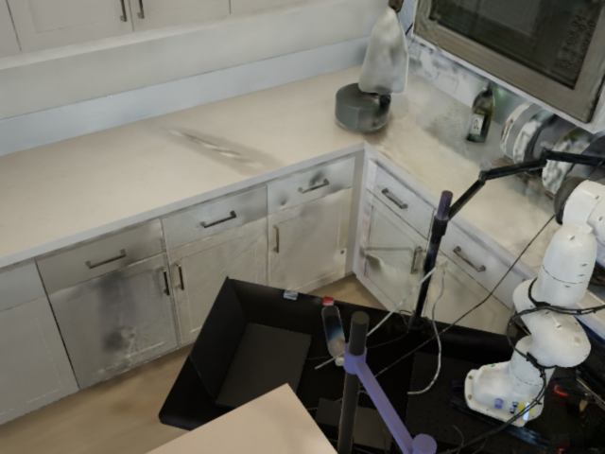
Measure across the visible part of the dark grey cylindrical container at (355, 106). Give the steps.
Actual size ~ 24.6 cm
Endpoints: (335, 99), (387, 119)
Size in pixels = sqrt((387 - 335)**2 + (119 - 99)**2) = 56 px
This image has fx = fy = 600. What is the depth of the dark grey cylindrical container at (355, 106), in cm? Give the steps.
Depth = focal length * actual size / size in pixels = 600 * 24.6 / 56 = 263.6 cm
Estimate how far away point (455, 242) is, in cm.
236.5
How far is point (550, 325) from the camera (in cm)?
147.2
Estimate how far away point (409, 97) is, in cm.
297.9
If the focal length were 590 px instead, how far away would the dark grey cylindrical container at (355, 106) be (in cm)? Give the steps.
Depth = focal length * actual size / size in pixels = 590 * 24.6 / 56 = 259.2 cm
